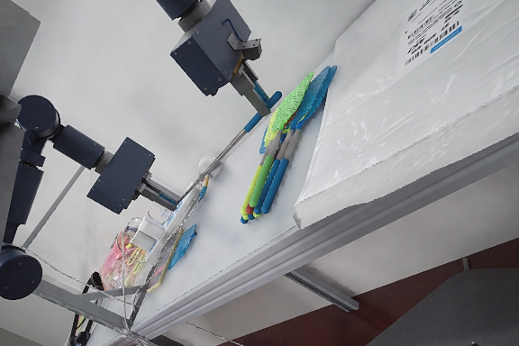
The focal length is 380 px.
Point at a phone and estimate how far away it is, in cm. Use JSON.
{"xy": [163, 260], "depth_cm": 91.5}
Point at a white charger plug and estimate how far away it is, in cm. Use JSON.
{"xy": [146, 227], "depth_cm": 97.8}
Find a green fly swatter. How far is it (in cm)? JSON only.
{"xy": [283, 115], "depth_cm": 66.1}
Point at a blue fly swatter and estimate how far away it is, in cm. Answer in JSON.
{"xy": [316, 85], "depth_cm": 61.7}
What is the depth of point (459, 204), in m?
0.957
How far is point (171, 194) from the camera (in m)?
1.116
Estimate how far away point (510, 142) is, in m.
0.298
